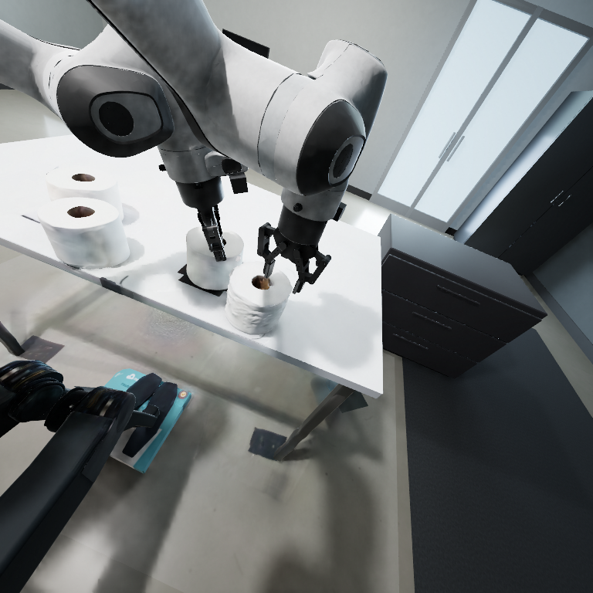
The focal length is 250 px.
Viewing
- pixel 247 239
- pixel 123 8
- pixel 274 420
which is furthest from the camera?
pixel 274 420

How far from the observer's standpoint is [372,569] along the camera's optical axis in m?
0.881

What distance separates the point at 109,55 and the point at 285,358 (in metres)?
0.508

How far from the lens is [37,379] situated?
1.776ft

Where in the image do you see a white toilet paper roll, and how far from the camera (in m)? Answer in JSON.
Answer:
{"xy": [79, 228], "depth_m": 0.467}

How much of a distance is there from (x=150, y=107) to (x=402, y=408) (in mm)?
1589

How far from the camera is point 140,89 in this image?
0.907 ft

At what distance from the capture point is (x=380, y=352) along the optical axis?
2.003 feet

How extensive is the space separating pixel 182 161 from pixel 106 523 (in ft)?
3.586

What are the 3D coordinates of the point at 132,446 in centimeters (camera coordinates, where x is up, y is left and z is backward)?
(-53.4, 58.3, -87.5)

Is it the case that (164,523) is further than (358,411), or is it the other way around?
(358,411)

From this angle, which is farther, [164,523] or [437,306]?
[437,306]

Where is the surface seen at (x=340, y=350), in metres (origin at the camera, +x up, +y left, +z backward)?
(-0.127, -0.102, -0.577)

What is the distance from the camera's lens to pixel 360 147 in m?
0.263

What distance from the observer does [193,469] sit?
933 millimetres

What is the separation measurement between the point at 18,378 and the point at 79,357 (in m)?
0.675

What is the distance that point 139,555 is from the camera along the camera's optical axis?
2.465ft

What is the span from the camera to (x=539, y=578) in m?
1.002
